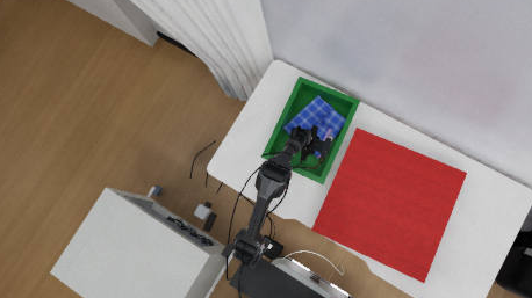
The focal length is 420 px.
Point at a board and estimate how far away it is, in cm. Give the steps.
Location: (382, 182)
Endpoints: (333, 180), (445, 228)
Apparent size = √((445 − 333)² + (228 − 180)²) = 122 px
Physical size ≈ 45.2 cm
Distance = focal length × physical size / apparent size = 420 × 45.2 / 122 = 155.6 cm
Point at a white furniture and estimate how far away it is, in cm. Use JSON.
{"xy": [123, 226], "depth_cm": 191.4}
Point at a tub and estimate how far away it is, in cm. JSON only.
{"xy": [346, 109], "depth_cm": 179.0}
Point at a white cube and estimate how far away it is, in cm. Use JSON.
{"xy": [200, 212], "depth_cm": 242.9}
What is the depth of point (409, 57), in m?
1.27
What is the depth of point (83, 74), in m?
2.81
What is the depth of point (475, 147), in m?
1.62
